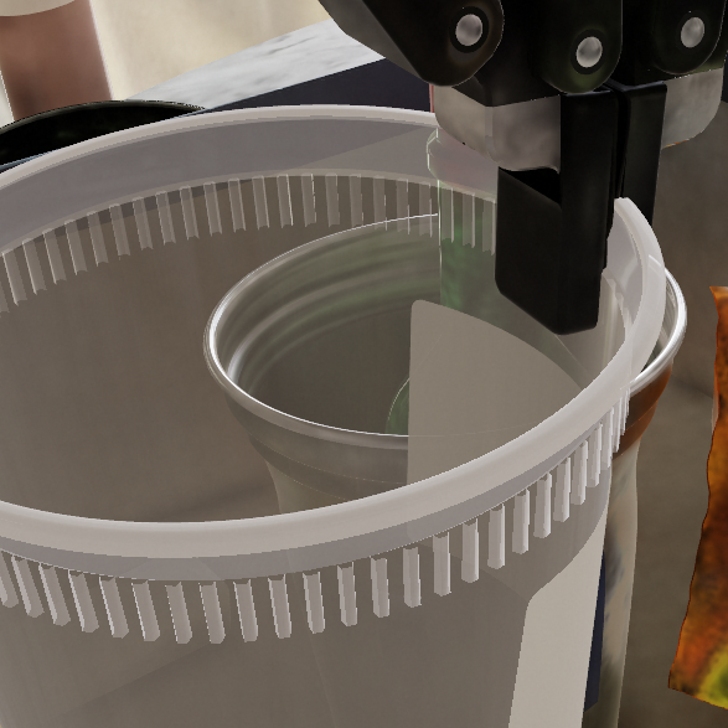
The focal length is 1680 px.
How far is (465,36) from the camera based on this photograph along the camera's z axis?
0.22 meters

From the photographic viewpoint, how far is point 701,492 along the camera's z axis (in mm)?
500

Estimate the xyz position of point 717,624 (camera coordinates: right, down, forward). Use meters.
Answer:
(0.072, 0.053, 0.342)

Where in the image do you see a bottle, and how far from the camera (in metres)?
(34, 13), 0.696 metres

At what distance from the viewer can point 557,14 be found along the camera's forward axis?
22.6cm

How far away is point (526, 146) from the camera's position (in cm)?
23.9

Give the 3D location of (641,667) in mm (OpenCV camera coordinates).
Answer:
(73, 79, 435)

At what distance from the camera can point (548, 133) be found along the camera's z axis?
240mm

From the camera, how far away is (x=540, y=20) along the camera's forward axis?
0.23 metres

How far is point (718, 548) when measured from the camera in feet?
1.14

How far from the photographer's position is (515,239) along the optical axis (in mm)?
260
